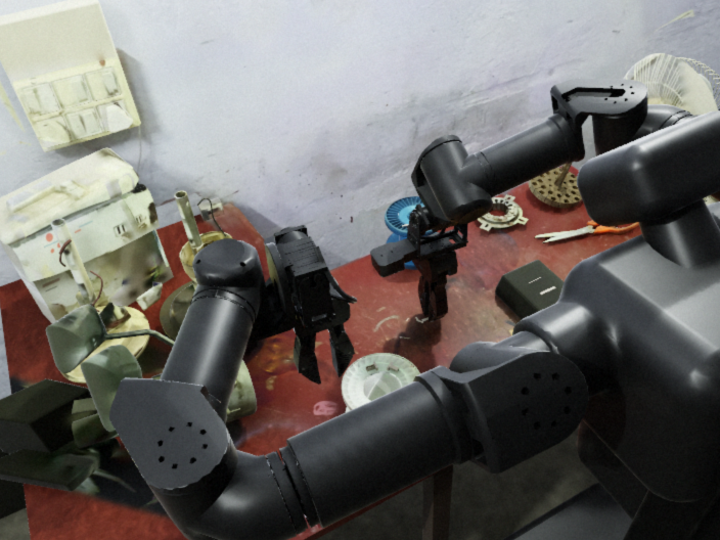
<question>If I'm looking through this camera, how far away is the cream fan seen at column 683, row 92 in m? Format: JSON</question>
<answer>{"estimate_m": 1.6}</answer>
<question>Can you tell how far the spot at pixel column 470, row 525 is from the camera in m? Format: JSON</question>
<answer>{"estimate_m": 1.7}</answer>
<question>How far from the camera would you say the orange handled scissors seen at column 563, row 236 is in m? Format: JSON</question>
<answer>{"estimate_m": 1.4}</answer>
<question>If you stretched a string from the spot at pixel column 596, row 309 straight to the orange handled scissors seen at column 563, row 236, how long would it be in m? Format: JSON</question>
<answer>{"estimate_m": 0.8}</answer>
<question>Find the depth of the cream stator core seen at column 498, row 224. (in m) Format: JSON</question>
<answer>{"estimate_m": 1.5}</answer>
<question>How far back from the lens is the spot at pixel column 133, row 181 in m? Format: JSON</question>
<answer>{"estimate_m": 1.2}</answer>
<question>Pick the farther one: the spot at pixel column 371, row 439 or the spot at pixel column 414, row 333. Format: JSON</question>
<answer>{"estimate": "spot at pixel column 414, row 333"}</answer>
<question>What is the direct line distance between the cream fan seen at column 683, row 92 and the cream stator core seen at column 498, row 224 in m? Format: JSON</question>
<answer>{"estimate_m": 0.6}</answer>
